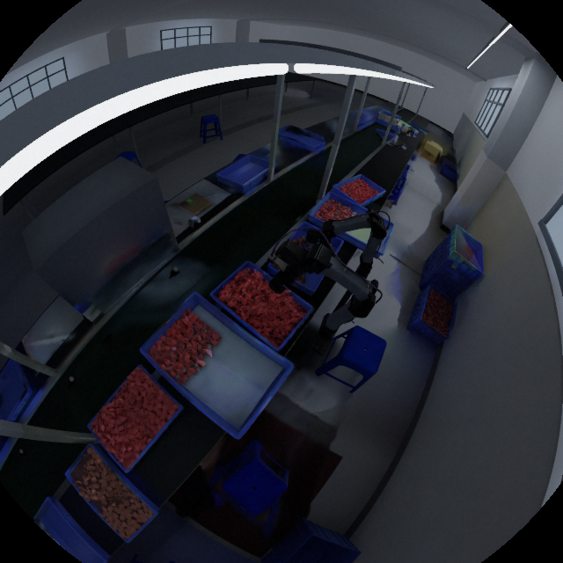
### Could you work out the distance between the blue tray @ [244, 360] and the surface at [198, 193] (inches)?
50.2in

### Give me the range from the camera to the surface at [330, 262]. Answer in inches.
27.8in

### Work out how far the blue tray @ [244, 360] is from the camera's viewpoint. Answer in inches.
38.1in

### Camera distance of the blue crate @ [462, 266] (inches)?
71.5in

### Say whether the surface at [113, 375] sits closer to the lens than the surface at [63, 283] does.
No

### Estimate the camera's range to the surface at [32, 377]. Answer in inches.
29.2in

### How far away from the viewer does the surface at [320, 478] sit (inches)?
51.1in

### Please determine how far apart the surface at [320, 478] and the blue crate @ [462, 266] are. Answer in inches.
86.8in

